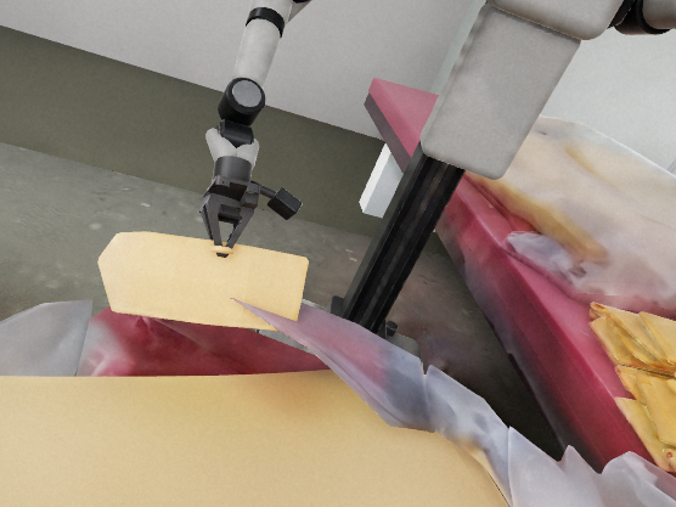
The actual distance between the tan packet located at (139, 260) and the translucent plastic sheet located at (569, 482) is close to 24.7 inches.
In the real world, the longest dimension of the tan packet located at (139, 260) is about 11.4 inches.
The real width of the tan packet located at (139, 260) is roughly 4.6 inches.
